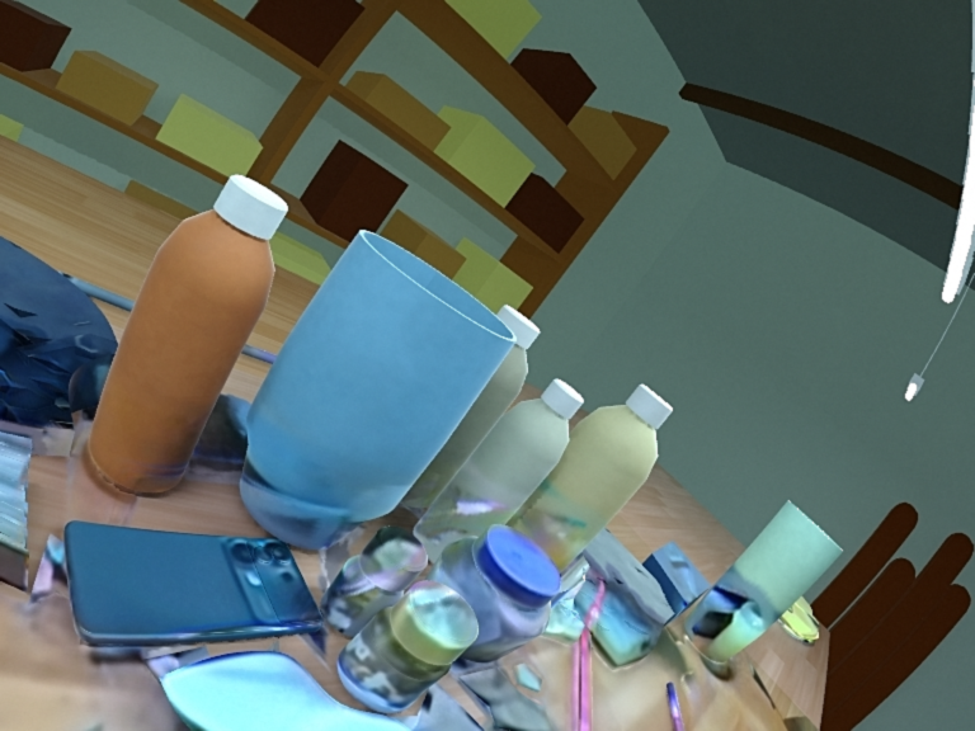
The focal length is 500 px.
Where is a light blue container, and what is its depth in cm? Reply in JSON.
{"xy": [405, 353], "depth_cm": 27.5}
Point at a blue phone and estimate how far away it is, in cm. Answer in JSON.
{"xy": [193, 581], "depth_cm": 23.6}
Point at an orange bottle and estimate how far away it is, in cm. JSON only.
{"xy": [136, 410], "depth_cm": 24.3}
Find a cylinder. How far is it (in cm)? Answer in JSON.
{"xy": [758, 575], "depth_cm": 56.4}
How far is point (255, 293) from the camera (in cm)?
25.5
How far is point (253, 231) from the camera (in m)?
0.243
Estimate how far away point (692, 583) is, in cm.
66.5
